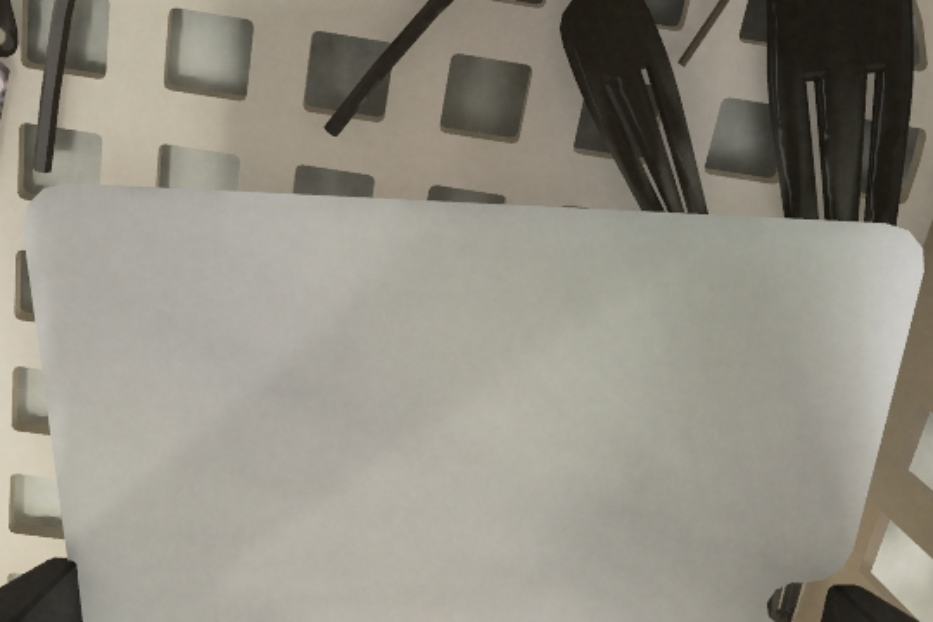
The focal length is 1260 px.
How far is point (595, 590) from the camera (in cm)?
11.6
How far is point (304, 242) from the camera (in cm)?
10.1
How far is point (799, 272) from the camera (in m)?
0.102
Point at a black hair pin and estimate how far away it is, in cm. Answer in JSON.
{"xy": [355, 104], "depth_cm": 12.7}
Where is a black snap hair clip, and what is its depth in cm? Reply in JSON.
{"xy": [807, 26], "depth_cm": 12.4}
